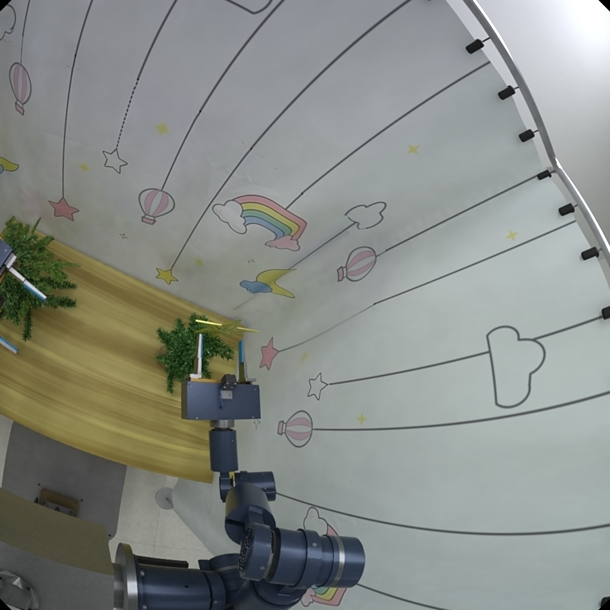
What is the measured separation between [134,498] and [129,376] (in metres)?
0.98

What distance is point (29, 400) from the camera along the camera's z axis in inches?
22.03

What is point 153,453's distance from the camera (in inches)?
30.49

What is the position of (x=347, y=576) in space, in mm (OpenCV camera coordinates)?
(48, 309, 228)

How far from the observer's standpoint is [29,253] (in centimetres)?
46.6

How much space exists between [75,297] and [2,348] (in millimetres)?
312

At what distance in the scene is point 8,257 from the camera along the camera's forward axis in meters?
0.29

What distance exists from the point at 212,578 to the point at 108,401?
24.61 inches

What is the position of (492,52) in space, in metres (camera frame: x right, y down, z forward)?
(0.705, -0.950, 0.637)

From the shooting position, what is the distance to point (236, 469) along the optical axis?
49.6cm

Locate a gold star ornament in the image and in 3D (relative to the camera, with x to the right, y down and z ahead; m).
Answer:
[220,329], at (-0.179, 0.052, 0.597)

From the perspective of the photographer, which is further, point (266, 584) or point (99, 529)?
point (99, 529)

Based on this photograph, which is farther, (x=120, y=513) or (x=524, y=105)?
(x=120, y=513)

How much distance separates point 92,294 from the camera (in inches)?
31.28

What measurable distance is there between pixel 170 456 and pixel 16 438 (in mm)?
707

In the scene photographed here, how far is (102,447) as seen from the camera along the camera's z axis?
0.67 m

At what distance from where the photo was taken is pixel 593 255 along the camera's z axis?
260mm
